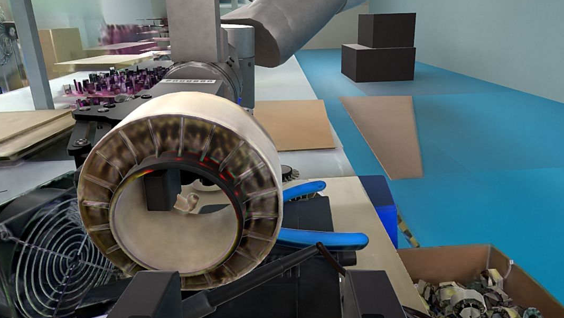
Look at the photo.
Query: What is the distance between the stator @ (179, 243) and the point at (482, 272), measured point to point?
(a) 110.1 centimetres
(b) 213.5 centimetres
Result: a
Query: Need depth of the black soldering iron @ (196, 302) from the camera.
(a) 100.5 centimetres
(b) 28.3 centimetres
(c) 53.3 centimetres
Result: b
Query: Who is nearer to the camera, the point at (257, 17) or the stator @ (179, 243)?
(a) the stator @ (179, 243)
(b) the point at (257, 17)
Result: a
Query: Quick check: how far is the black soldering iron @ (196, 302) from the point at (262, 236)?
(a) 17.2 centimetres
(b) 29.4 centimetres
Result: a
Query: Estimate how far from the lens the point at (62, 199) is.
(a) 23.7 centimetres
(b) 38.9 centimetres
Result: b
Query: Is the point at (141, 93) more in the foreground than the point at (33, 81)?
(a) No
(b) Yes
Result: b
